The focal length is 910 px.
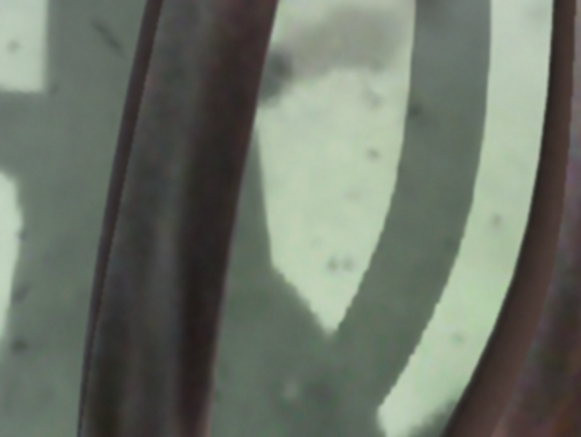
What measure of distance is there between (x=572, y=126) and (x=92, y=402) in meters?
0.055

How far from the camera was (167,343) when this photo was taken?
0.080 meters

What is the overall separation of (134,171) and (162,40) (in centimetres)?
1.2

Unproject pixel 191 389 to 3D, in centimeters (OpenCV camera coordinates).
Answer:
(-0.9, 1.6, 8.1)

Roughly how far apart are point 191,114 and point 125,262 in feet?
0.048

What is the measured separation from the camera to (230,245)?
0.086m

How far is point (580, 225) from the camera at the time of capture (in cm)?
9.2

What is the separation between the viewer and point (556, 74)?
98 millimetres

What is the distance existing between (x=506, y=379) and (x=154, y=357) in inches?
1.42

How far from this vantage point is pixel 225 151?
0.273 feet

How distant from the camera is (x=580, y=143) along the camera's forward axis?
0.094m

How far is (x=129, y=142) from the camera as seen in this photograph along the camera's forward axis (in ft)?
0.273

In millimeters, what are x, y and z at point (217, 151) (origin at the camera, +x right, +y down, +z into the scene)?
(-7, -6, 82)

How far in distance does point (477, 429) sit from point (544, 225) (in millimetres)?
22

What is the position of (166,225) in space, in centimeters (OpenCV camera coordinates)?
(-1.1, 0.1, 8.0)

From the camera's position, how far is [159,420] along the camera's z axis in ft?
0.261

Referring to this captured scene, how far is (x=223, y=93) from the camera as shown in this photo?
0.083 metres
